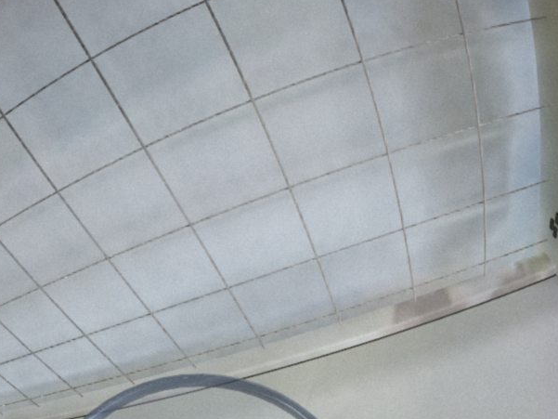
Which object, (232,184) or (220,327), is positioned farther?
(220,327)

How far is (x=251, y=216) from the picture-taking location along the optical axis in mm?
323

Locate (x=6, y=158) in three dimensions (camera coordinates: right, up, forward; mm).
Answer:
(-199, 46, 266)

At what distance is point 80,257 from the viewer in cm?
32.2

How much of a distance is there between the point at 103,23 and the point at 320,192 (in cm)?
19.4

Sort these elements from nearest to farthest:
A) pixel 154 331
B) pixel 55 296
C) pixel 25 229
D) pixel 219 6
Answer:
pixel 219 6
pixel 25 229
pixel 55 296
pixel 154 331

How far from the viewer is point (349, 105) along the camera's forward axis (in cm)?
28.3

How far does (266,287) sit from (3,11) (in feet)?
0.99

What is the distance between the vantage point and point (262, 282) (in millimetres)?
360

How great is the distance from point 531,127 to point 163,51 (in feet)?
0.93

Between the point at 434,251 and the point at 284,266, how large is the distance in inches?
5.37

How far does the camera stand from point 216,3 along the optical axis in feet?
0.78

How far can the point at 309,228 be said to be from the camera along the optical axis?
0.33 metres

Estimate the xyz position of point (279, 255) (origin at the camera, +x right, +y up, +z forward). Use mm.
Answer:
(1, -37, 345)

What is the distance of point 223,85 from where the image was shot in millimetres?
266

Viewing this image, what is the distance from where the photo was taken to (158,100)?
0.870ft

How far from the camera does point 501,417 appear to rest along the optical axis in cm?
23.9

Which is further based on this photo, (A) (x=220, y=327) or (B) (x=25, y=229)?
(A) (x=220, y=327)

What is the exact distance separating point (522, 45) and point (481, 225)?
0.16 m

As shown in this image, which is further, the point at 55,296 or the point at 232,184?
the point at 55,296

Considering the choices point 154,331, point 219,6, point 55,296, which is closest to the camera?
point 219,6

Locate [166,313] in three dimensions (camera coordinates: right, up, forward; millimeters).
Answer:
(-103, -95, 367)

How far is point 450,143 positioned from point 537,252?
149 millimetres
